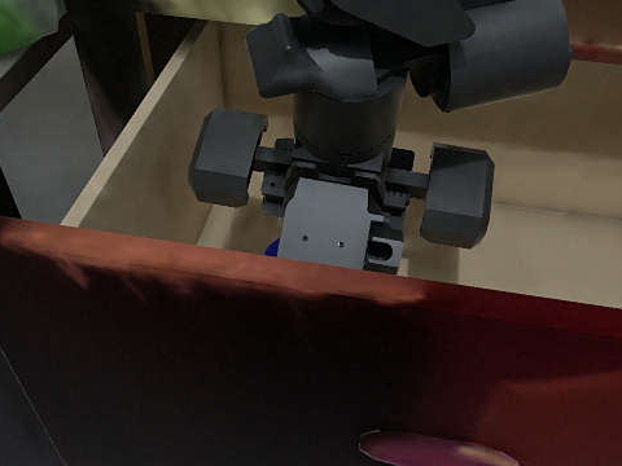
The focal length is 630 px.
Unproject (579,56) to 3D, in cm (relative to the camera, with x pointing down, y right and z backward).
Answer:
(-11.2, 17.1, -39.8)

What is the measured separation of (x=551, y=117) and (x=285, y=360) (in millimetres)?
349

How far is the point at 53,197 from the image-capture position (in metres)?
1.082

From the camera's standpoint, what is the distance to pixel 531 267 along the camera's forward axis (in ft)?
1.767

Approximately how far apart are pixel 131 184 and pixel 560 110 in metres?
0.349

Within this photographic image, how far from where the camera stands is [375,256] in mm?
360

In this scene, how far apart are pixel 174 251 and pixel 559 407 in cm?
18.3

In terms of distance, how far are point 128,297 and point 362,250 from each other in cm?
12.7

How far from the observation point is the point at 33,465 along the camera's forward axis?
473mm

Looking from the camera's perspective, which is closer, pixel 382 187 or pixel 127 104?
pixel 382 187

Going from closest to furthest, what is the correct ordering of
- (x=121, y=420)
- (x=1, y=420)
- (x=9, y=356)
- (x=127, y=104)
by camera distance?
(x=9, y=356), (x=121, y=420), (x=1, y=420), (x=127, y=104)

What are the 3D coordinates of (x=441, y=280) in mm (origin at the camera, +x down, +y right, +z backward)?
(40, 109, -525)

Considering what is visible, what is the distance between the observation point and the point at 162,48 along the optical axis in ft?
1.601

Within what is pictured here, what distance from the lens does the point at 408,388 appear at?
290 millimetres

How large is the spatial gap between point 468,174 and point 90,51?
0.287 metres

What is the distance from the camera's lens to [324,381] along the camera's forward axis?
0.298m

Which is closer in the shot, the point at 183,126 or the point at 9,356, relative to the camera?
the point at 9,356

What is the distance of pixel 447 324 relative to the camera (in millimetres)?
253

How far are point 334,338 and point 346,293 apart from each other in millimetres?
30

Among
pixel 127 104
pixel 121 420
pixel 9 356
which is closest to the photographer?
pixel 9 356

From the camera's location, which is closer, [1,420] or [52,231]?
[52,231]

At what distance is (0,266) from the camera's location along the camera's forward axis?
279mm

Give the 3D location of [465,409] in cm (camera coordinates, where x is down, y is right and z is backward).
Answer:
(8.3, 7.2, -29.4)
